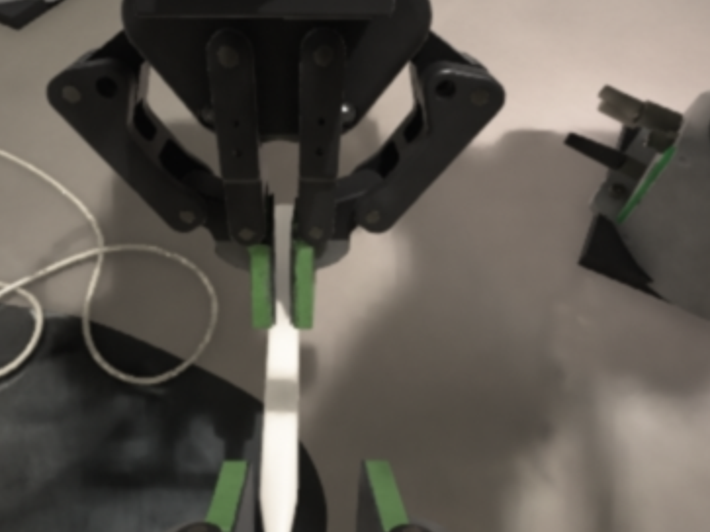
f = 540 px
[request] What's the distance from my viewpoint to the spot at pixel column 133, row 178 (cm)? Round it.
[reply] 16 cm
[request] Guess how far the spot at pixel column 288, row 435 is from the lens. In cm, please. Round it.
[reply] 18 cm
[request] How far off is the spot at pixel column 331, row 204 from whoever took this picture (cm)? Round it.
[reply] 17 cm
